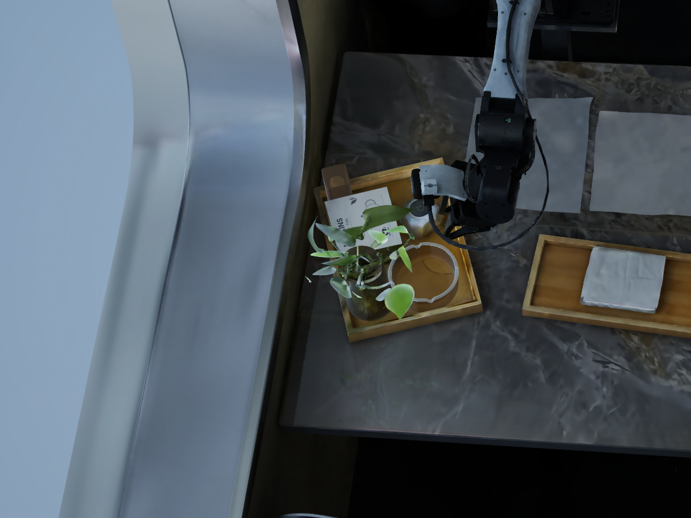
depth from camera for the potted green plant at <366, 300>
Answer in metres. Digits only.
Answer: 4.50
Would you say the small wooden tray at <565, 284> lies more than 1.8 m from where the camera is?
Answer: yep
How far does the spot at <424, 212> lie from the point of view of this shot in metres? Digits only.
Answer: 4.59
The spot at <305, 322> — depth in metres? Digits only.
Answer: 4.56
